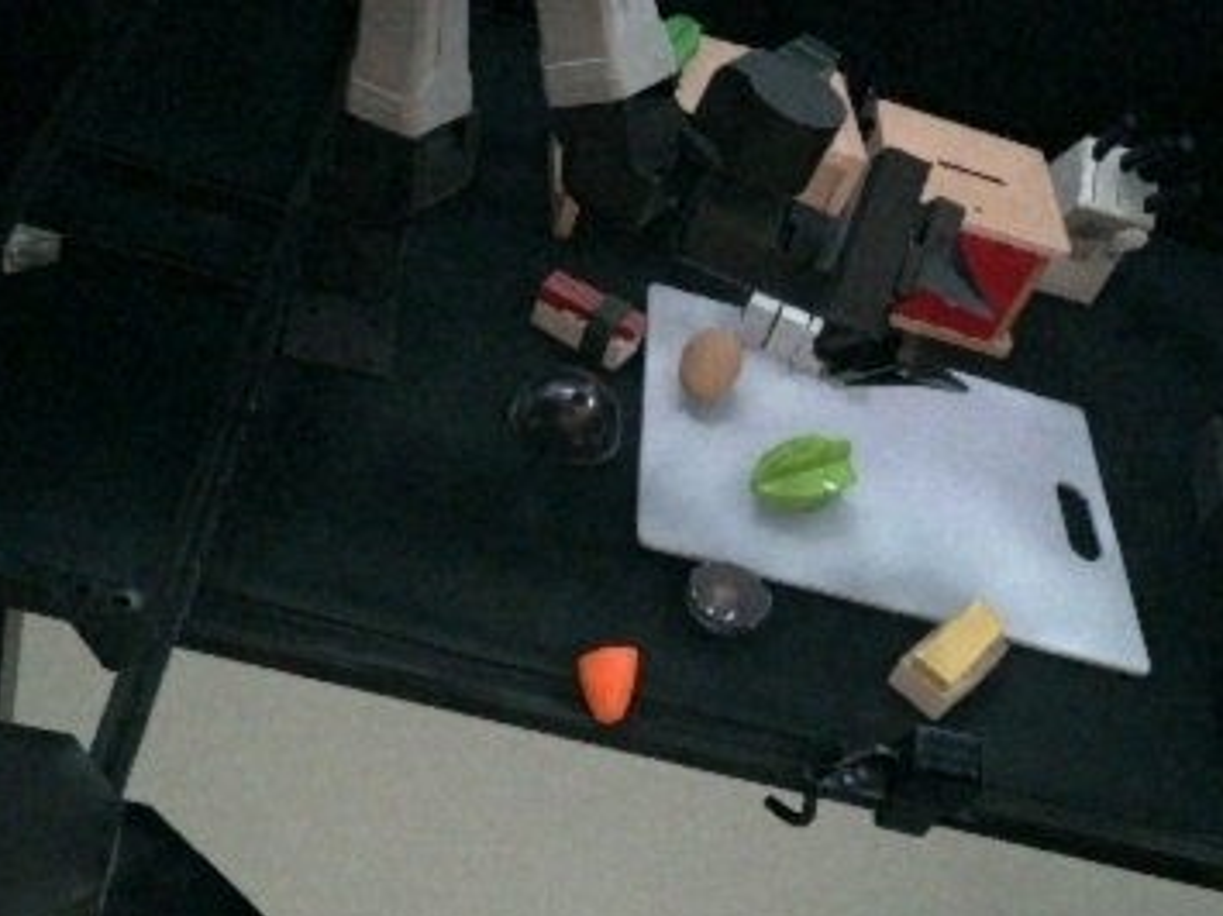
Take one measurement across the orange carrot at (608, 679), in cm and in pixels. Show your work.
Physical span ≈ 4.1 cm
Edges: (608, 647), (608, 722)
Span in the image = 722 - 647 = 75 px
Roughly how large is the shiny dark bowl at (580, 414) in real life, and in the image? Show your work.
Physical span ≈ 7.0 cm
Edges: (509, 414), (619, 414)
Span in the image = 619 - 509 = 110 px
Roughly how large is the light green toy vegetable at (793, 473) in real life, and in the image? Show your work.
Physical span ≈ 7.0 cm
Edges: (751, 473), (853, 473)
Span in the image = 853 - 751 = 102 px
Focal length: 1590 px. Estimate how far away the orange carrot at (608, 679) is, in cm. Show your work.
Depth = focal length × physical span / span in the image = 1590 × 4.1 / 75 = 86.9 cm
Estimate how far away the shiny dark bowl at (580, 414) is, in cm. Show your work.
Depth = focal length × physical span / span in the image = 1590 × 7.0 / 110 = 101.2 cm
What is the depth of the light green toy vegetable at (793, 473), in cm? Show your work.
Depth = focal length × physical span / span in the image = 1590 × 7.0 / 102 = 109.1 cm
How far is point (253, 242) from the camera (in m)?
1.076
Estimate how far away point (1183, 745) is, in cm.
101.6
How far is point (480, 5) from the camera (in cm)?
139.2
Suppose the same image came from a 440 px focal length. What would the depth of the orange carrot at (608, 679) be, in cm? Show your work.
Depth = focal length × physical span / span in the image = 440 × 4.1 / 75 = 24.1 cm
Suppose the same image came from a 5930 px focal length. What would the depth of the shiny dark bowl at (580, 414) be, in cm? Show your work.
Depth = focal length × physical span / span in the image = 5930 × 7.0 / 110 = 377.4 cm
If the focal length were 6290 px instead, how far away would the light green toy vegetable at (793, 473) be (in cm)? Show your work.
Depth = focal length × physical span / span in the image = 6290 × 7.0 / 102 = 431.7 cm
